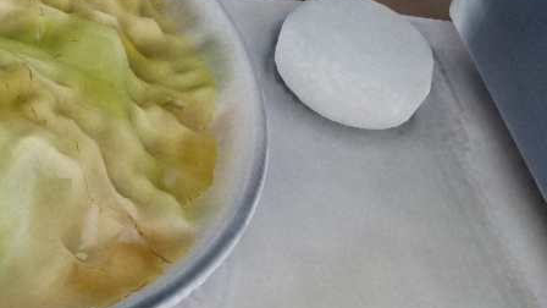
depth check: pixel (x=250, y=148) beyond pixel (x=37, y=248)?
Yes
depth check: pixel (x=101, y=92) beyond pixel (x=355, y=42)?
No
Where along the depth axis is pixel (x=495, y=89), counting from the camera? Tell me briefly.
The camera sees pixel (x=495, y=89) at a depth of 17.1 inches.
